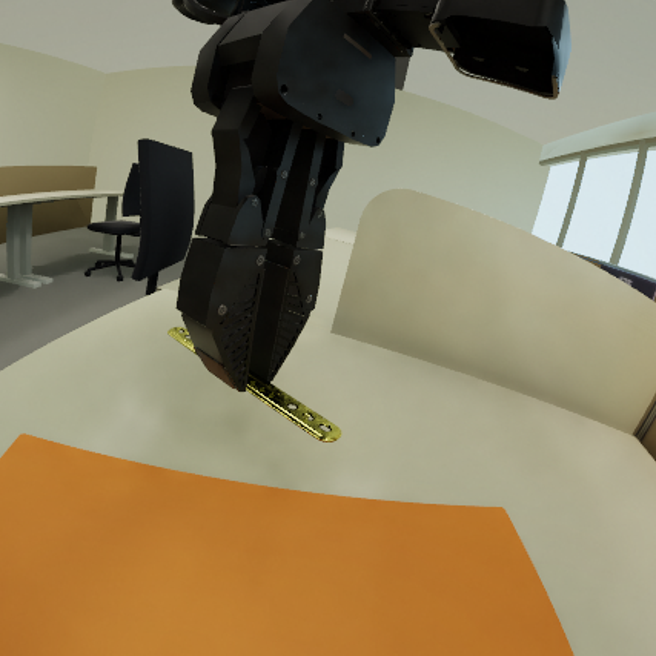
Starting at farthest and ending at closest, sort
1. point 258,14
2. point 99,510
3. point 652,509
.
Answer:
1. point 652,509
2. point 99,510
3. point 258,14

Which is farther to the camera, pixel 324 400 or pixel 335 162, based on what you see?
pixel 324 400

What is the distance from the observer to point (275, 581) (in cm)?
13.5

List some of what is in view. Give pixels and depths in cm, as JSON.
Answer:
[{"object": "gold metal bar", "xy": [268, 395], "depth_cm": 17.9}]

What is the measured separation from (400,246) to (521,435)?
0.26 meters

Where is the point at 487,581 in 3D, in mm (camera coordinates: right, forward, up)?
(96, 157, -140)

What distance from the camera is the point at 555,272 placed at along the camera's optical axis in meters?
0.41

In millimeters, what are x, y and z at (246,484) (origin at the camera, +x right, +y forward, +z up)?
(-47, 190, -89)

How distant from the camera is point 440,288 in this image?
0.44 metres

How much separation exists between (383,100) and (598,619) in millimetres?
328

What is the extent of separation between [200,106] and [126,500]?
0.20 m

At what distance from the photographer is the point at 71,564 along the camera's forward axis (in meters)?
0.11

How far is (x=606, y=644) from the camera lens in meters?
0.11

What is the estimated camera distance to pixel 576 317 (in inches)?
16.65

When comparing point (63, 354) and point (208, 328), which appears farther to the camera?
point (63, 354)

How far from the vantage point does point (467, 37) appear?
121 mm

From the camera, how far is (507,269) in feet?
1.38

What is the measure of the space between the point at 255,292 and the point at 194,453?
0.11 m
